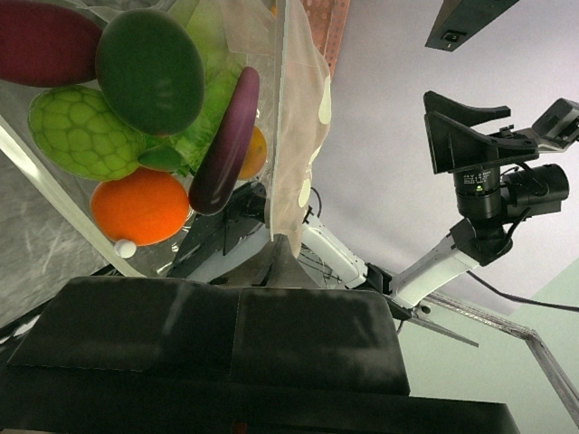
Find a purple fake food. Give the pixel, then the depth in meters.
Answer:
(232, 154), 0.228 meters

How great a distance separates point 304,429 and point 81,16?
0.238 meters

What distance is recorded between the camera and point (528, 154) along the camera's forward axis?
10.02 inches

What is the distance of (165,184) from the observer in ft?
0.666

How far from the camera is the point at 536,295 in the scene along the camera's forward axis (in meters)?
0.800

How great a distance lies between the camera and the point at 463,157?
0.298 m

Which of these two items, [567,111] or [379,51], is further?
[379,51]

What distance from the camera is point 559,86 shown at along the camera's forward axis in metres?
0.495

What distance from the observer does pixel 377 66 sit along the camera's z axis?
0.593m

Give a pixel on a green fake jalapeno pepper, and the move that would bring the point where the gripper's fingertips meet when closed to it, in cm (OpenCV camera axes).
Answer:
(165, 155), offset (-9.9, -6.1, 4.7)

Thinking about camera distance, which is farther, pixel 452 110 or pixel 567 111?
pixel 452 110

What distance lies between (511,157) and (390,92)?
43.8 cm

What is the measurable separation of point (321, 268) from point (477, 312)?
23.17 inches

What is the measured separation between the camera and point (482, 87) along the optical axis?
21.24 inches

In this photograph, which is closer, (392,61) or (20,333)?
(20,333)

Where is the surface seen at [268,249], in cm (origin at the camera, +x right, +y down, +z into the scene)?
(-1.1, 1.6, 11.2)

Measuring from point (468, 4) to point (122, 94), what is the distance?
12.44 inches

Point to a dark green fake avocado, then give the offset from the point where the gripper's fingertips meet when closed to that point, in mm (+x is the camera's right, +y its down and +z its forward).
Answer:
[136,86], offset (-87, -88, -7)

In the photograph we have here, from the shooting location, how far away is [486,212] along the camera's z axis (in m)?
0.358

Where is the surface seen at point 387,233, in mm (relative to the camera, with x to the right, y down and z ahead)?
(349, 60, 797)
